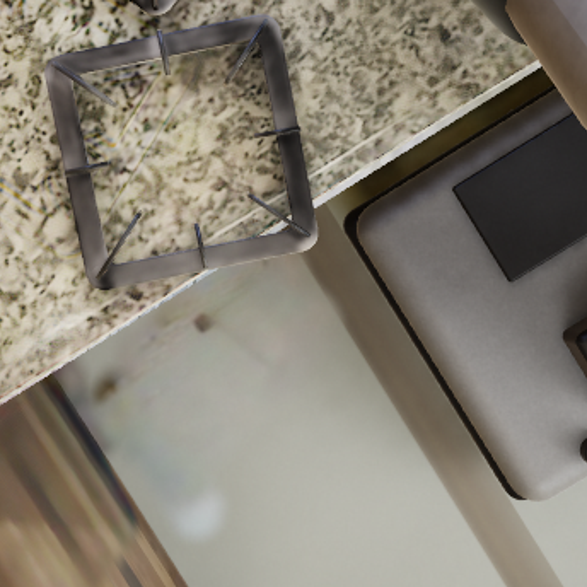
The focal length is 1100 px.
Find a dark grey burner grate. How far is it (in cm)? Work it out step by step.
Position in the image: (301, 195)
Endpoints: (158, 30), (206, 271)
Apparent span = √((206 − 158)² + (271 − 30)²) = 246 px
Physical span ≈ 18.0 cm
Depth = focal length × physical span / apparent span = 1100 × 18.0 / 246 = 80.5 cm
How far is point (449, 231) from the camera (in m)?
1.465
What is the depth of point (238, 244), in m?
0.835
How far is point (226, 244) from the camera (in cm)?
83.4
